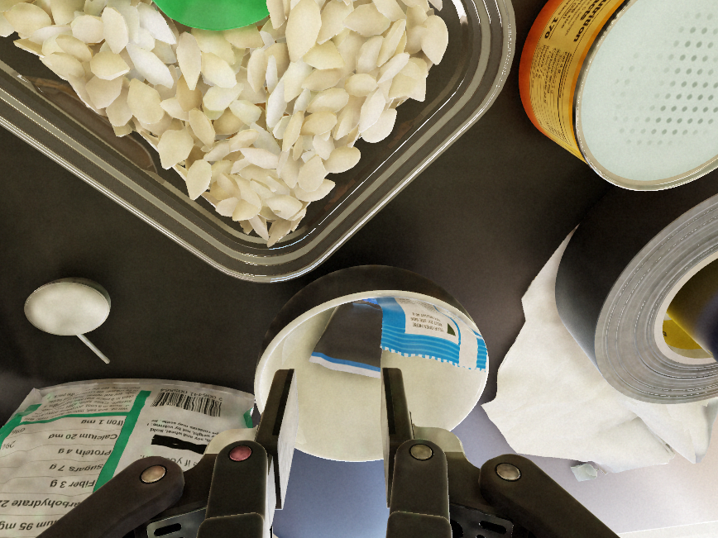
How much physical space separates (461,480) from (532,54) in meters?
0.183

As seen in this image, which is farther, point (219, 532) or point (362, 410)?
point (362, 410)

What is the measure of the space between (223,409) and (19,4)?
221 mm

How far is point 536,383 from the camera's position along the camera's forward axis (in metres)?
0.342

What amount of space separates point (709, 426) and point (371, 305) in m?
0.267

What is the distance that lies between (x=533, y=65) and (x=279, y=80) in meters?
0.114

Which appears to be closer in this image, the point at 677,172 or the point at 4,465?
the point at 677,172

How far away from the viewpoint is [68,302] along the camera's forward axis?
0.241 m

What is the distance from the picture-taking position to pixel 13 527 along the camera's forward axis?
20.3 cm

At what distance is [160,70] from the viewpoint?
170 mm

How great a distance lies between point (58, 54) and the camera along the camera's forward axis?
16.5 centimetres

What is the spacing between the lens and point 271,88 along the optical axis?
0.563 ft

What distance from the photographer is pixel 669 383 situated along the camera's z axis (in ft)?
0.952

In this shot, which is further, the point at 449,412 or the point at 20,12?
the point at 449,412

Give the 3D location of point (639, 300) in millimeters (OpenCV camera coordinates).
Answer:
(146, 16, 250)

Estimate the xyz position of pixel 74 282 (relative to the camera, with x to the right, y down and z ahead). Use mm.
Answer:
(-143, 7, 239)

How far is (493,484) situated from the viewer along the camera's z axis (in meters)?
0.103
